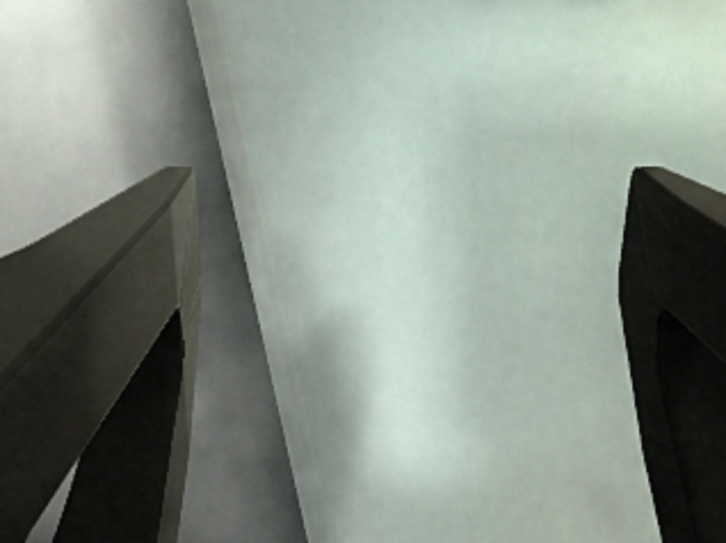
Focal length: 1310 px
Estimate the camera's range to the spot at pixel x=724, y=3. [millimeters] 162 millimeters
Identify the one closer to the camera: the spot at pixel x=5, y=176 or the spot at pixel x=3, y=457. the spot at pixel x=3, y=457
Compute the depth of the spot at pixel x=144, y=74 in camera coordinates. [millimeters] 194 millimeters
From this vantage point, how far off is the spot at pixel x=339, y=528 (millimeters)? 187 millimeters
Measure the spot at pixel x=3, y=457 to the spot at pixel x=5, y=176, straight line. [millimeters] 144 millimeters
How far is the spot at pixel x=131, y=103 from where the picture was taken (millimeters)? 196 millimeters
